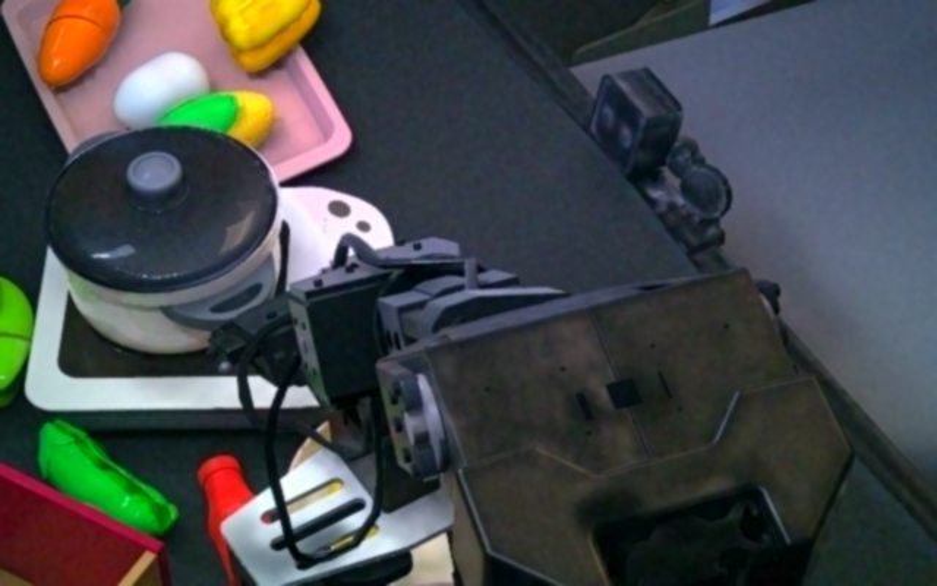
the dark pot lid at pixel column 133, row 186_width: 5 in
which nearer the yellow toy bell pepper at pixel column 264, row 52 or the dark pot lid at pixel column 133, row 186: the dark pot lid
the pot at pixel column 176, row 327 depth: 45 in
